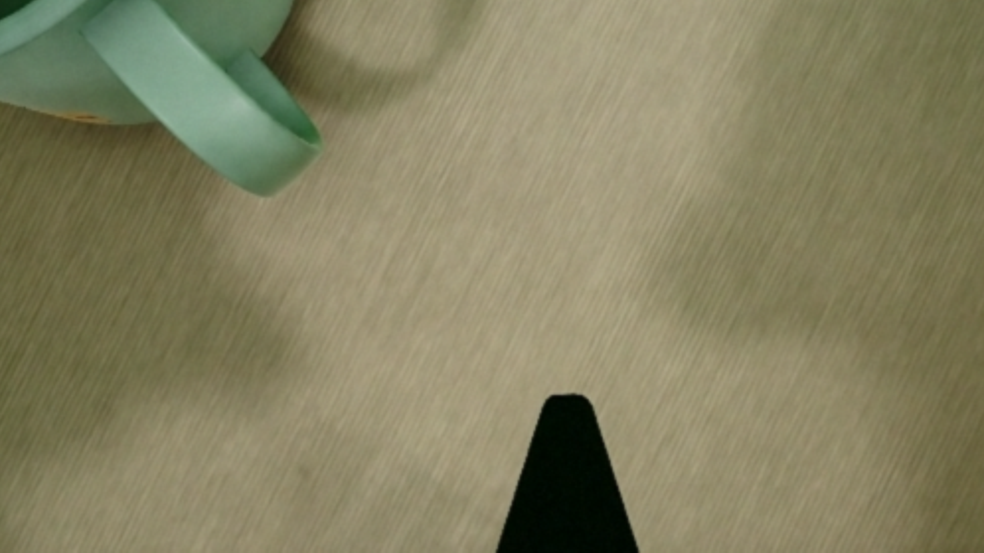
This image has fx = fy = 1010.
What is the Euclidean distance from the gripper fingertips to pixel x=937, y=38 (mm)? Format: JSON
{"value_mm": 152}

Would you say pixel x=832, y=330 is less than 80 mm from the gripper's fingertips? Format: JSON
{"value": false}

